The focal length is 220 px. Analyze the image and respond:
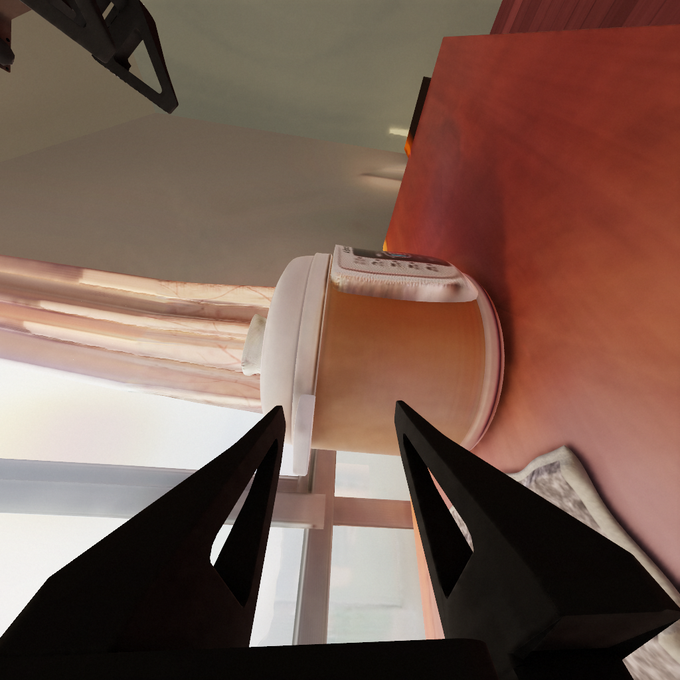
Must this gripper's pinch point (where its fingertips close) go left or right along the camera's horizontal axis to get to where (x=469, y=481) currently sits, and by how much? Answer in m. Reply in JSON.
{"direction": "right", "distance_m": 0.032}

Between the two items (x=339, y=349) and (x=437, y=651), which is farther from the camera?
(x=339, y=349)

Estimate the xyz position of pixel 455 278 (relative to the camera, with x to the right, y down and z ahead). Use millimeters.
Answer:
(121, -64, 236)

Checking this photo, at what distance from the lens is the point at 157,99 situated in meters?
0.227

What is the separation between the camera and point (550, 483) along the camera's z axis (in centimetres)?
16.6

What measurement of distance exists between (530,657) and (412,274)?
0.231 metres

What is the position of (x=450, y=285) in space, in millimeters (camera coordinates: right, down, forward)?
(113, -56, 229)

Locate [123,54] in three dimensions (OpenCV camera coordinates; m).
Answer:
(-0.212, -0.279, 0.220)

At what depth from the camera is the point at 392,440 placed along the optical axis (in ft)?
0.796

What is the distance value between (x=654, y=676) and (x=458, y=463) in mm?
187

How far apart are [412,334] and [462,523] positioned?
0.235 metres

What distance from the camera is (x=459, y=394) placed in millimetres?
219

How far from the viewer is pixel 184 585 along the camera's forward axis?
0.142ft

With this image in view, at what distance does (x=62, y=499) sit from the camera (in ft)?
1.671

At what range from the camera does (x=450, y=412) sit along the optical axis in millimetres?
223

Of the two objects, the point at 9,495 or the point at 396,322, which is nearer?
the point at 396,322

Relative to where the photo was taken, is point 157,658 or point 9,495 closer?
point 157,658

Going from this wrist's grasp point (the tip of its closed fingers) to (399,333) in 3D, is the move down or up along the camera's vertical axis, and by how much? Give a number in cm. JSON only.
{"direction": "up", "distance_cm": 4.3}

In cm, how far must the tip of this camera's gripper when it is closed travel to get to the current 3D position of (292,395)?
11.6

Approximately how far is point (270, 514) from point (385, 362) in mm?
151

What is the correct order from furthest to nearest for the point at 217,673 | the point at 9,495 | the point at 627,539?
the point at 9,495 → the point at 627,539 → the point at 217,673

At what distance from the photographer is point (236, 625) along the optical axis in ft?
0.203

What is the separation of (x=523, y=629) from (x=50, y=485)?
903 mm

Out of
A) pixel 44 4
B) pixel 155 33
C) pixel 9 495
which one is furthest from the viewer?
pixel 9 495

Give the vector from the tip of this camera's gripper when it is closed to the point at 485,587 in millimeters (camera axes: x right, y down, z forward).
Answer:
(31, 17, -64)

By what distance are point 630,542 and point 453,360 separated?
142 millimetres

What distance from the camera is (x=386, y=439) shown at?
24.1 cm
